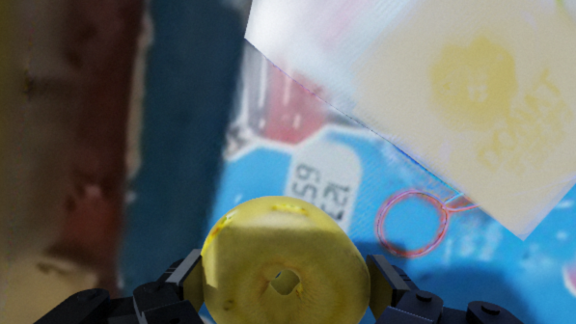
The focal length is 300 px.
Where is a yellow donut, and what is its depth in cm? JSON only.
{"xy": [326, 291], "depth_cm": 13.2}
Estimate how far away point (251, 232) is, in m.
0.125
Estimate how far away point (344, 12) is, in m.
0.160
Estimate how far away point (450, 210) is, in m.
0.183
